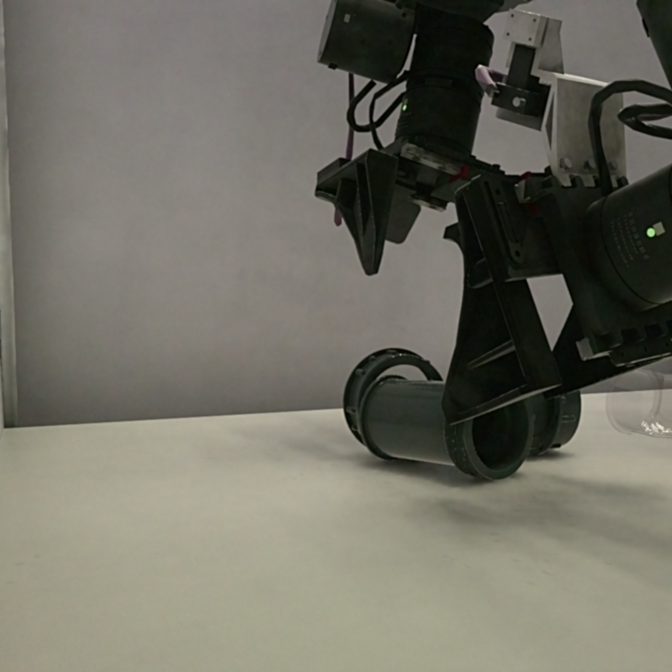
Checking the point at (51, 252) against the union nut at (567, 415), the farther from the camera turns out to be the point at (51, 252).
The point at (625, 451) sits 608 millimetres from the camera.
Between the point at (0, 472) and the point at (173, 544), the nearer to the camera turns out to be the point at (173, 544).
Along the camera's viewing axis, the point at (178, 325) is 879 millimetres out.
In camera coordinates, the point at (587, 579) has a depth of 340 millimetres.
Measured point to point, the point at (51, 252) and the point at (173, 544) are 505 millimetres apart.
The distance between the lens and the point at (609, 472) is 539 millimetres.
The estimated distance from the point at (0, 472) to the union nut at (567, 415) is 355 millimetres.
